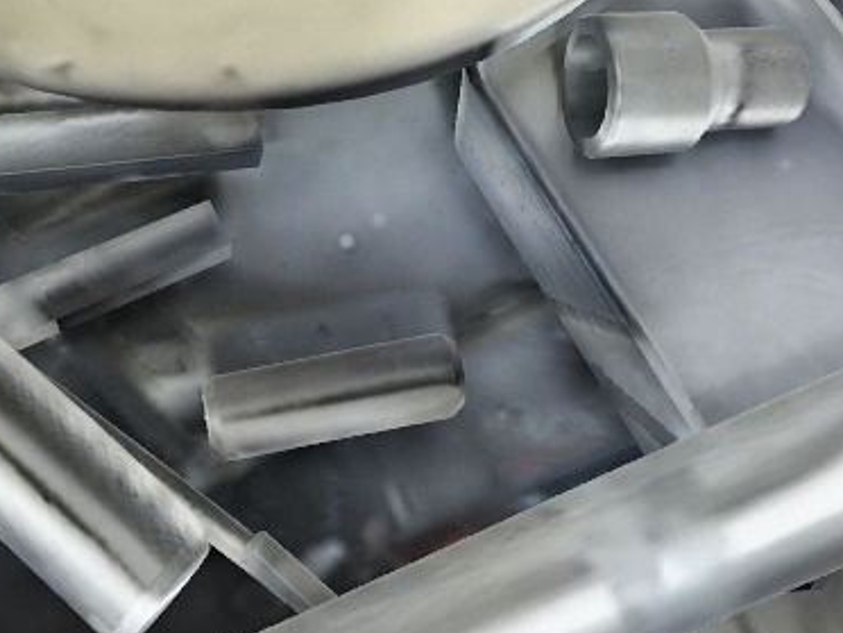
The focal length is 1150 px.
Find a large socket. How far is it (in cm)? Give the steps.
Location: (692, 73)
Edge pixels: (562, 87), (810, 78)
Apparent size = sqrt((810 - 562)^2 + (87 - 78)^2) = 248 px
True size: about 4.7 cm
Distance from the camera = focal length * true size / apparent size = 1150 * 4.7 / 248 = 21.8 cm
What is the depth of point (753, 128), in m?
0.23
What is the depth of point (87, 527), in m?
0.16
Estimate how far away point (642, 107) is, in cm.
21.4
